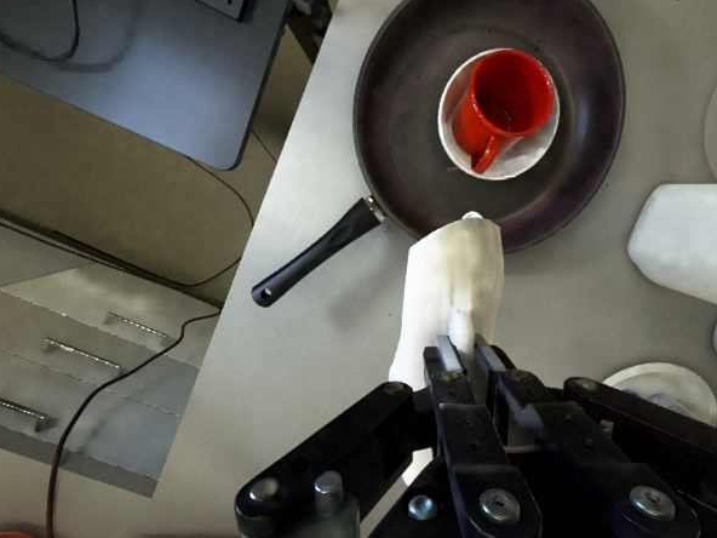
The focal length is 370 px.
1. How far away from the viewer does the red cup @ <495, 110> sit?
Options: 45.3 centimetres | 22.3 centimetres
45.3 centimetres
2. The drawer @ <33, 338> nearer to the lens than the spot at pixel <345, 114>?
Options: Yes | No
No
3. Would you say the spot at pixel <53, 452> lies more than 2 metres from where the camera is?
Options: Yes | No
No
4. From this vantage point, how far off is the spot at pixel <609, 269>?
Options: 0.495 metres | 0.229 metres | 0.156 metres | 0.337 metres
0.495 metres
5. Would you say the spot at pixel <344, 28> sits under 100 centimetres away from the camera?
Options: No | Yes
Yes
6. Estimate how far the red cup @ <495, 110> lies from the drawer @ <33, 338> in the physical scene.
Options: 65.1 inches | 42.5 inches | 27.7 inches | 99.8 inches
42.5 inches
